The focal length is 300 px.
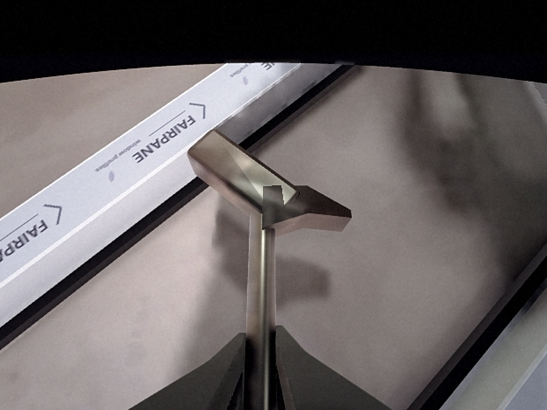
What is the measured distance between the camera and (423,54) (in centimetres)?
1.8

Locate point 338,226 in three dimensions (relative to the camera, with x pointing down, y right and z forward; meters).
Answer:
(0.011, 0.032, 0.149)

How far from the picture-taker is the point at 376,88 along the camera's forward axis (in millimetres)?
224

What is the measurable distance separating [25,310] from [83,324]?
0.031m

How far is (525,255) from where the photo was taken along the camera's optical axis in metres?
0.183

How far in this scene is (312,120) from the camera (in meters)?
0.214

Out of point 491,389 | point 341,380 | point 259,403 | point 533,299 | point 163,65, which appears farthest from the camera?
point 533,299

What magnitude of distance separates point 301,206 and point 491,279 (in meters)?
0.131

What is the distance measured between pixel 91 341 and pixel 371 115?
0.227 m

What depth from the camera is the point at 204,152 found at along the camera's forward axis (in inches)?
5.61

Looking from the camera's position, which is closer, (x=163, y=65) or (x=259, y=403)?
(x=163, y=65)

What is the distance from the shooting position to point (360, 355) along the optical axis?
0.542ft

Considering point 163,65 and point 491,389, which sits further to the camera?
point 491,389

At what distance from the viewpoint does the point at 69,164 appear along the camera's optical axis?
203 millimetres

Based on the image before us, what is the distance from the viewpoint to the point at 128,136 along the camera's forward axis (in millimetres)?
174

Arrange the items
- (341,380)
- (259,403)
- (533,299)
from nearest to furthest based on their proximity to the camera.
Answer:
(341,380) < (259,403) < (533,299)

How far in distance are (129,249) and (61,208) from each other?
0.043 m

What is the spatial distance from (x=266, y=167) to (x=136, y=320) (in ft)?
0.382

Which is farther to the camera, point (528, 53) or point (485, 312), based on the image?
point (485, 312)

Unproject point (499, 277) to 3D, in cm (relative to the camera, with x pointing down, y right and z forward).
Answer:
(4.3, 13.3, 17.9)

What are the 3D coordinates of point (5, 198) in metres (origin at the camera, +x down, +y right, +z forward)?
(-0.004, -0.175, 0.195)

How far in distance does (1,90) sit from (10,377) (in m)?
0.198

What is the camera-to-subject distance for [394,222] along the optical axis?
190 mm
